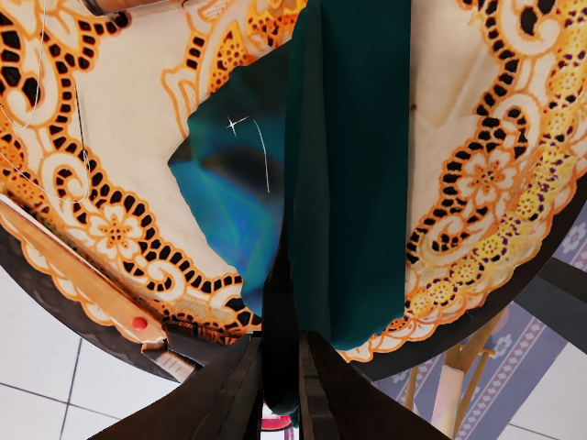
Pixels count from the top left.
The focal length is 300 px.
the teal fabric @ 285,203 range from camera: 0.075m.
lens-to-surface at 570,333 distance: 0.331m.
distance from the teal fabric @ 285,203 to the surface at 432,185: 0.151m.
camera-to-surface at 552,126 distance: 0.186m.
